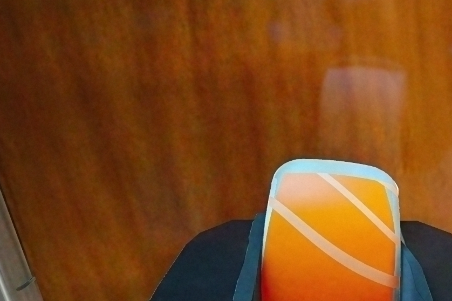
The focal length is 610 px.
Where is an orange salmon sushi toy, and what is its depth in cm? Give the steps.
Position in the image: (338, 294)
Endpoints: (262, 251), (400, 251)
Span in pixels = 400 - 262 = 138 px
Physical span ≈ 2.7 cm
Distance = focal length * physical span / span in pixels = 610 * 2.7 / 138 = 11.9 cm
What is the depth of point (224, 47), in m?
0.164
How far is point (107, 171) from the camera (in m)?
0.184
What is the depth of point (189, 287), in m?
0.109
